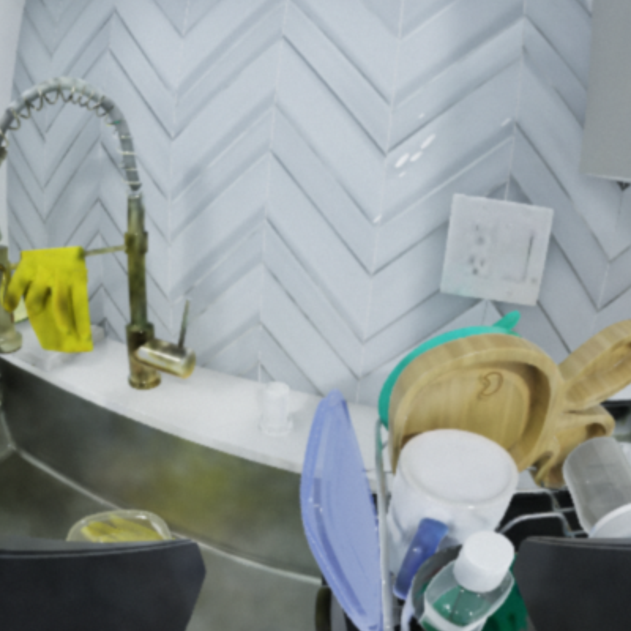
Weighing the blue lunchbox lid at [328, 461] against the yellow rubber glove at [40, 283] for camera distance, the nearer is the blue lunchbox lid.
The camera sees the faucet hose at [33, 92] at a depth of 342 mm.
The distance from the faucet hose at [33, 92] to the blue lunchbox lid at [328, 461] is 450 mm.
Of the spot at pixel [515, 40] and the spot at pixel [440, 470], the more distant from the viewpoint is the spot at pixel [515, 40].
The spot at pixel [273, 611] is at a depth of 500 mm.
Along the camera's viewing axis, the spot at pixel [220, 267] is 584 mm out.
